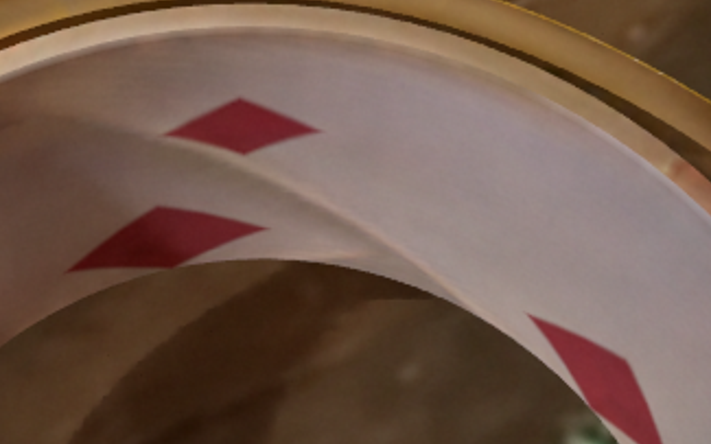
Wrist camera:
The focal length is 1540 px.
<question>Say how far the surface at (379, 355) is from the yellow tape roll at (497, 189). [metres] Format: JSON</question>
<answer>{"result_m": 0.069}</answer>
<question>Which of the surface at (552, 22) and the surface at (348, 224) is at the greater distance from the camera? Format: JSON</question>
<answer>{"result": "surface at (348, 224)"}</answer>
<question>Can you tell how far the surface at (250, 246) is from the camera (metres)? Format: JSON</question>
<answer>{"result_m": 0.145}</answer>
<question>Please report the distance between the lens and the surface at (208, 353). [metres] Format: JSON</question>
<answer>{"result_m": 0.185}</answer>
